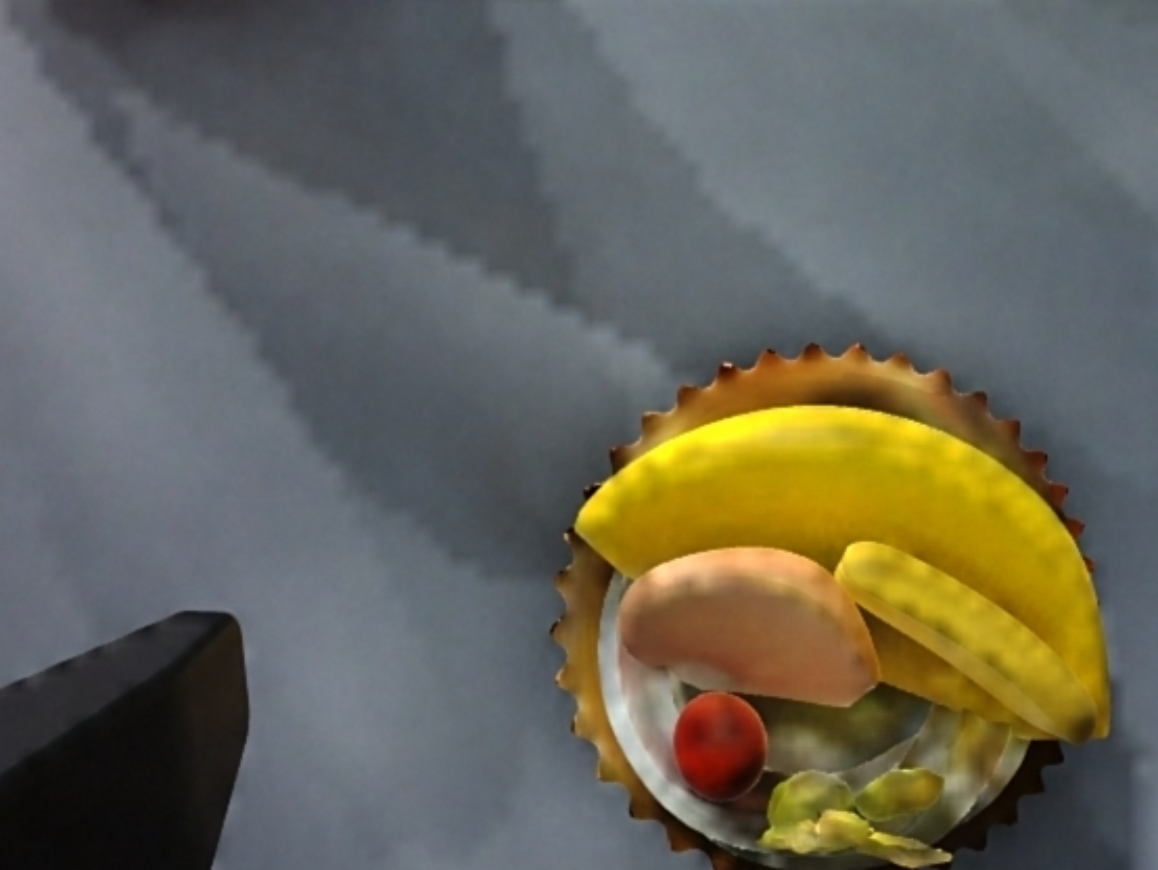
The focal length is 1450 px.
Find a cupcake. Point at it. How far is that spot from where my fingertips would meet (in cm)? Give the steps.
Where the fingertips would meet: at (797, 692), depth ≈ 11.5 cm
Cupcake: at (830, 548), depth ≈ 15.2 cm
Forward = object depth - fingertip depth = 15.2 - 11.5 = 3.7 cm
Right of the fingertips ≈ 0.5 cm
Down from the fingertips ≈ -1.3 cm
Distance = √(forward² + right² + down²) = √(3.7² + 0.5² + (-1.3)²) = 4.0 cm
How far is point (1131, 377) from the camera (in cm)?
21.6
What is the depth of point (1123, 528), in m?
0.22
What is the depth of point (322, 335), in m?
0.21
